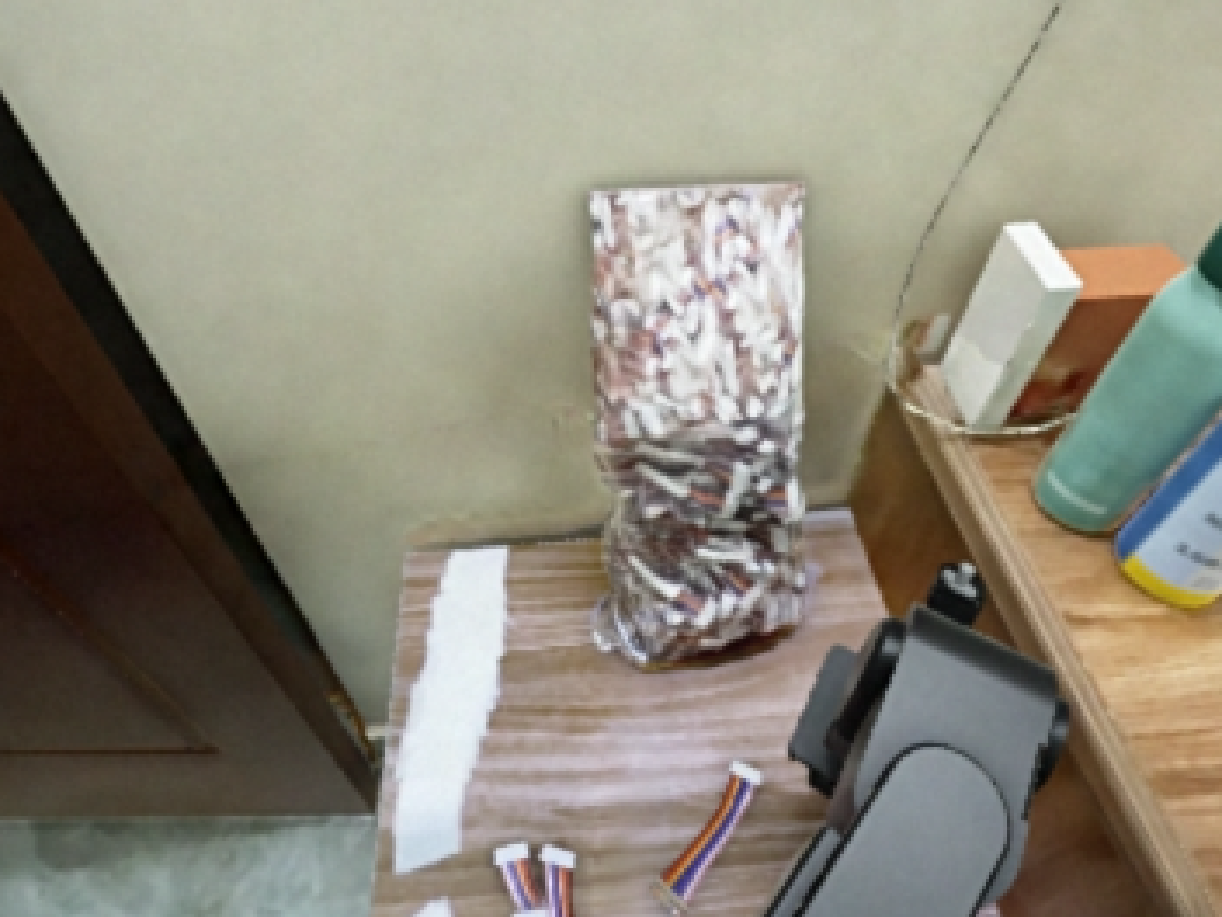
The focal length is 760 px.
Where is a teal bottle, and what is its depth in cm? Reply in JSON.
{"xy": [1161, 390], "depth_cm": 39.6}
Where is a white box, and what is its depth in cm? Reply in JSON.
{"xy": [1001, 345], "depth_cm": 49.2}
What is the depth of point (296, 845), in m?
1.072
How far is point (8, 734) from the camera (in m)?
0.836
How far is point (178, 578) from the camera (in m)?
0.597
